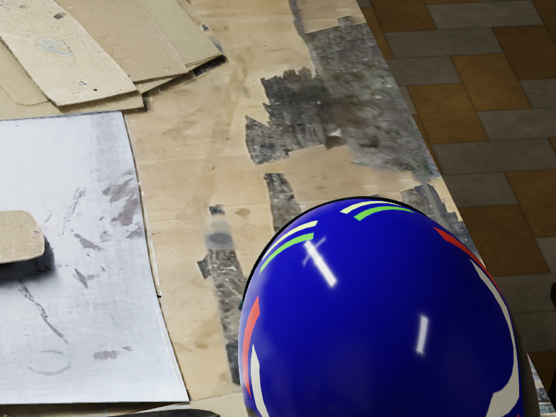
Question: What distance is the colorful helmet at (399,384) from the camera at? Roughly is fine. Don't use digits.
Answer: one hundred eighty-eight centimetres

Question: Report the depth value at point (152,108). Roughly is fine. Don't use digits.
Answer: two hundred sixty-five centimetres

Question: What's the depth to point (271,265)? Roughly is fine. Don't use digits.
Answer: one hundred ninety-five centimetres

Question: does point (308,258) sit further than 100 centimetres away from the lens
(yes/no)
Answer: yes

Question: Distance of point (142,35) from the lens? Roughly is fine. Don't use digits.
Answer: two hundred seventy-six centimetres

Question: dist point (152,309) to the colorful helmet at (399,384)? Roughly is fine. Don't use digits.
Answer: forty-eight centimetres

